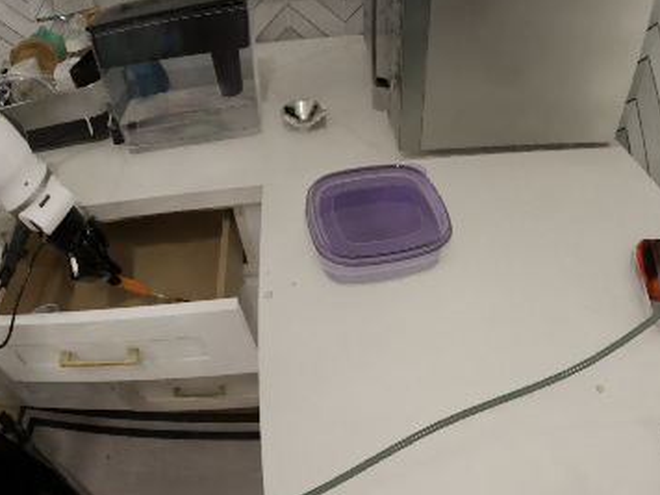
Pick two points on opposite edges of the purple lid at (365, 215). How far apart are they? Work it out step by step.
Real size ≈ 16.4 cm
Edges: (307, 224), (444, 205)
Size in the image = sqrt((444 - 307)^2 + (224 - 205)^2) = 138 px
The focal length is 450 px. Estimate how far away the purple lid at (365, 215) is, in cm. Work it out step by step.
Distance from the camera = focal length * real size / size in the image = 450 * 16.4 / 138 = 53.5 cm
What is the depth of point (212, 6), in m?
0.616
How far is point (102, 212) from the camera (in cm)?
65.2
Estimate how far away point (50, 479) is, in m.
0.886
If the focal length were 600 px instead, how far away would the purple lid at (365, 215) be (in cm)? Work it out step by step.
Distance from the camera = focal length * real size / size in the image = 600 * 16.4 / 138 = 71.3 cm
